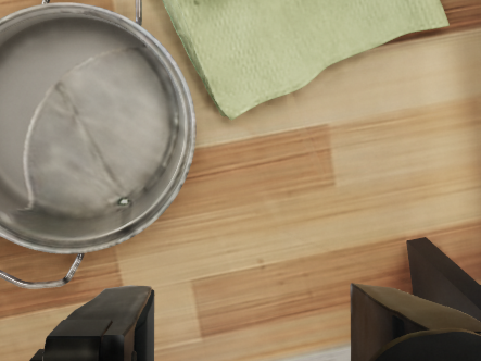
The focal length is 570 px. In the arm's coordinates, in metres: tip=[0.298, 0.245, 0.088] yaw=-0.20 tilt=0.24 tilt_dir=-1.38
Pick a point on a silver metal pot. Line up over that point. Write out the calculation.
Silver metal pot: at (52, 97)
Where the gripper would land: (210, 201)
Error right in the picture ≈ -0.068 m
Error up in the picture ≈ 0.048 m
Picture right, in the arm's axes = (cos(yaw), sin(yaw)) = (cos(-0.20), sin(-0.20)) = (0.980, -0.199)
Picture up, in the arm's axes = (-sin(yaw), cos(yaw)) = (0.199, 0.980)
Move = error right × picture right + error up × picture up = -0.068 × (0.980, -0.199) + 0.048 × (0.199, 0.980) = (-0.057, 0.061) m
New position = tip + move = (0.298, 0.245) + (-0.057, 0.061) = (0.241, 0.306) m
Length of the move = √((-0.057)² + 0.061²) = 0.083 m
Lined up before the move (within 0.02 m)? 0.083 ≥ 0.02, so no
